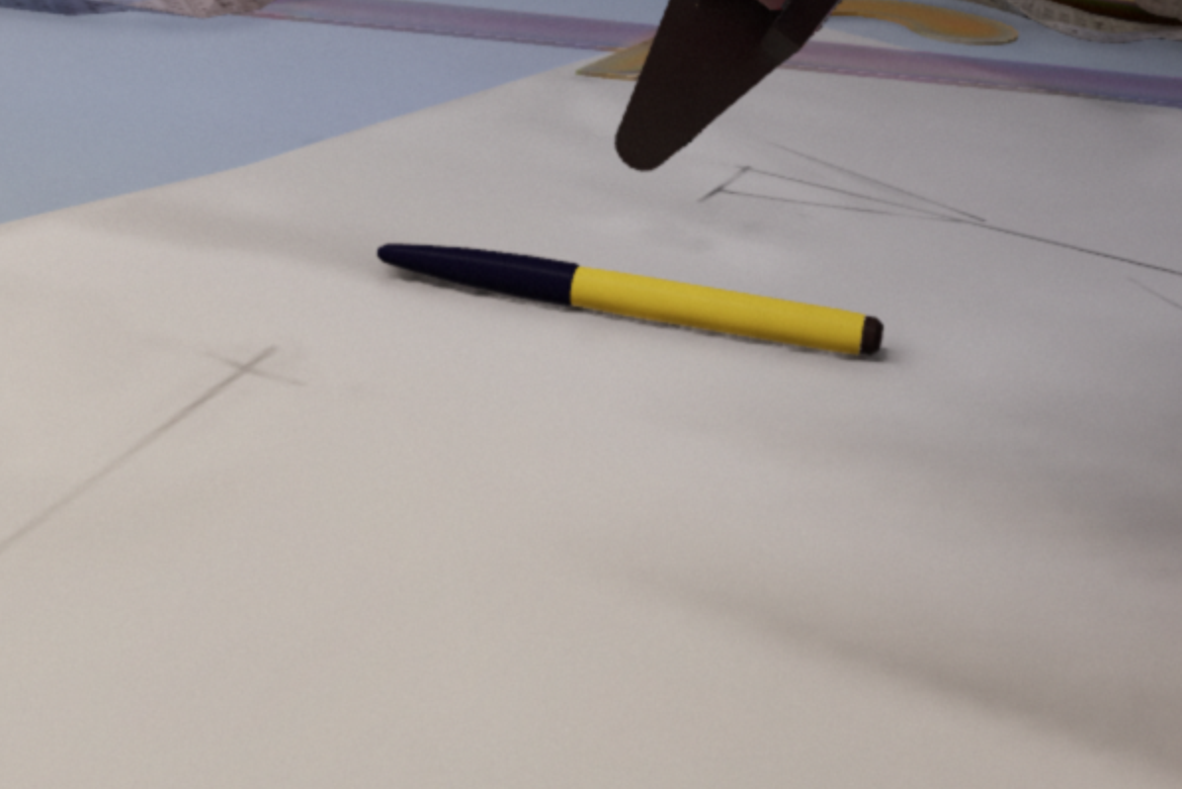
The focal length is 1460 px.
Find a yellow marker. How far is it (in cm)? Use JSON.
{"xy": [637, 301], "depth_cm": 35.9}
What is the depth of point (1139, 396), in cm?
35.5
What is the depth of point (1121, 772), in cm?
22.6
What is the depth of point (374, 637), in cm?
23.6
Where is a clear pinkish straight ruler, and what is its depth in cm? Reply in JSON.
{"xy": [1171, 87], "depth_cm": 66.4}
